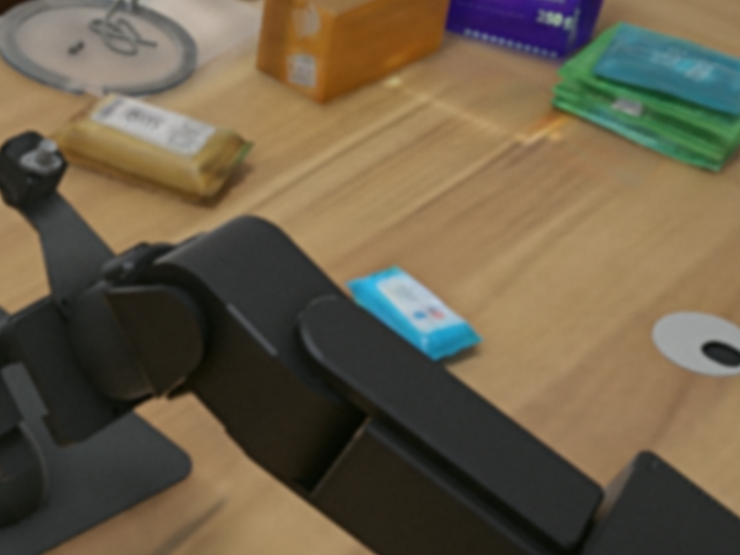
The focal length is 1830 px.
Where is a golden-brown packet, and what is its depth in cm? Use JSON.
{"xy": [149, 145], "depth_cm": 126.7}
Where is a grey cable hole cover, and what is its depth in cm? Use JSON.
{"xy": [672, 334], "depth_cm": 120.6}
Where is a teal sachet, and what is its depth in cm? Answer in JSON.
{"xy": [649, 57], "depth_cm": 143.4}
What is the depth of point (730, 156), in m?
1.391
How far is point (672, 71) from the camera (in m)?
1.415
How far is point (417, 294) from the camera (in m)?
1.180
